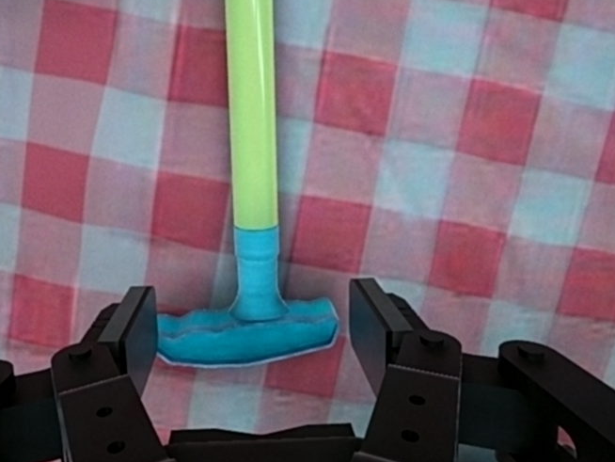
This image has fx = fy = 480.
Determine whether the spot at column 217, row 259 or the spot at column 557, row 364 is closer to the camera. Answer: the spot at column 557, row 364
The spot at column 40, row 221 is less than 110 mm from camera, true? Yes or no? Answer: no
For this image, determine the depth of the spot at column 187, row 245. Answer in mm. Answer: 207 mm
